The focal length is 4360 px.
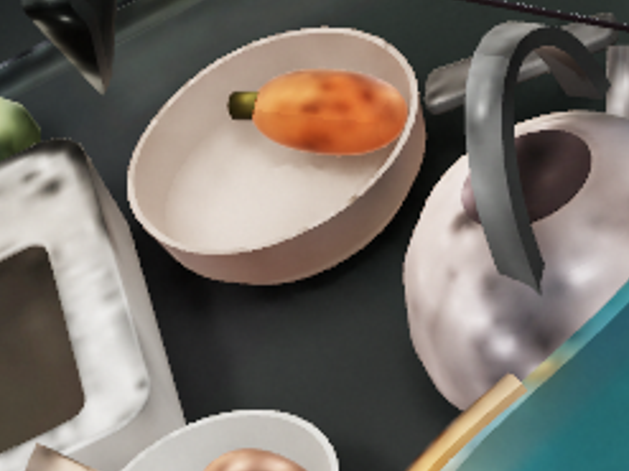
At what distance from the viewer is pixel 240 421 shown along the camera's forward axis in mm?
1559

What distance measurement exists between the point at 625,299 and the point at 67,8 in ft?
0.815

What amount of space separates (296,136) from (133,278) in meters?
0.086

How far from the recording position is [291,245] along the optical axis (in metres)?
1.621

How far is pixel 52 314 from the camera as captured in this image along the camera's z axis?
1623 millimetres

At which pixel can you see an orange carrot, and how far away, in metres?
(294, 113), 1.678 metres

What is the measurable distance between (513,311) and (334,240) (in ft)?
0.448

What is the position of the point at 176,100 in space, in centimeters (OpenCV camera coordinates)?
(-5.4, -5.3, 171.0)

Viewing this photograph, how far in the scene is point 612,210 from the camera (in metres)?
1.508

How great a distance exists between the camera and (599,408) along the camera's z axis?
1.405 m

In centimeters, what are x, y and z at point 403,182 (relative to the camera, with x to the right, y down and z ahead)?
(3.3, -2.0, 163.9)

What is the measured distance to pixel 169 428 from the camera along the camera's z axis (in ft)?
5.171

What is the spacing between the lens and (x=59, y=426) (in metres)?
1.570

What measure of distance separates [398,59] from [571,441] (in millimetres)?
304

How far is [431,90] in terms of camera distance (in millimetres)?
1653
